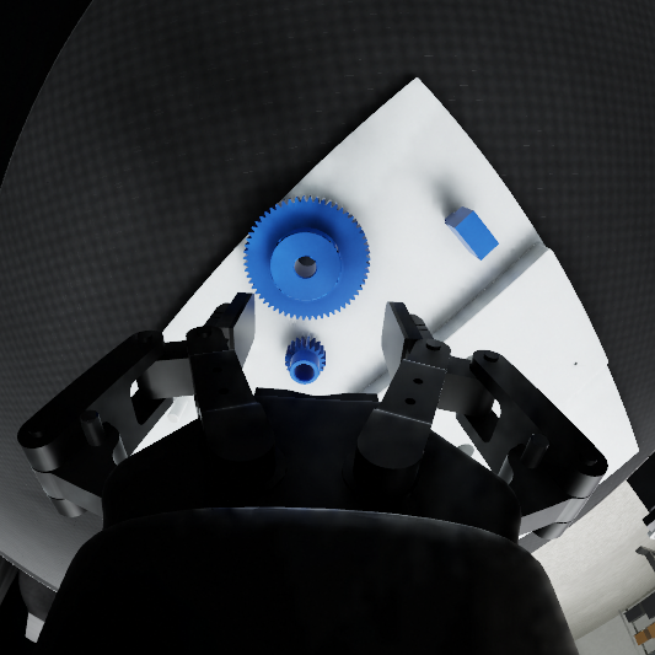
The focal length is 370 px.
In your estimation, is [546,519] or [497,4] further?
[497,4]

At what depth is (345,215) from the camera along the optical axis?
16.9 centimetres

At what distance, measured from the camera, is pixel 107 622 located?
2.0 centimetres

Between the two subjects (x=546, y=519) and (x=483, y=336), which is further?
(x=483, y=336)

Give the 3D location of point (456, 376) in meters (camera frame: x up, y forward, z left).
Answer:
(-0.015, 0.109, -0.040)

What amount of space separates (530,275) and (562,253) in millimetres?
40

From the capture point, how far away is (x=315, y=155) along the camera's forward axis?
171 mm

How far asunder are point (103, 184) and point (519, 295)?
239mm

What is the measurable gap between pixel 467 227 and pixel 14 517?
24.35 inches

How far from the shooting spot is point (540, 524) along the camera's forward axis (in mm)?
67

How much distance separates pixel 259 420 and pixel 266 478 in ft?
0.036

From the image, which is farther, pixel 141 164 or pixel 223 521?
pixel 141 164

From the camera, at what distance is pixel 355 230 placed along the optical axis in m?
0.172

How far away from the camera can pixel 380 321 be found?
203 millimetres

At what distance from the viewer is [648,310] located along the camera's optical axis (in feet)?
0.677

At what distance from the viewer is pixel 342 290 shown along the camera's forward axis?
7.27 inches

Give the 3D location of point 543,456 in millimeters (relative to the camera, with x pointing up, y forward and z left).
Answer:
(-32, 75, -52)

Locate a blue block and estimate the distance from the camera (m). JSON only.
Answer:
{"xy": [463, 226], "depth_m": 0.155}
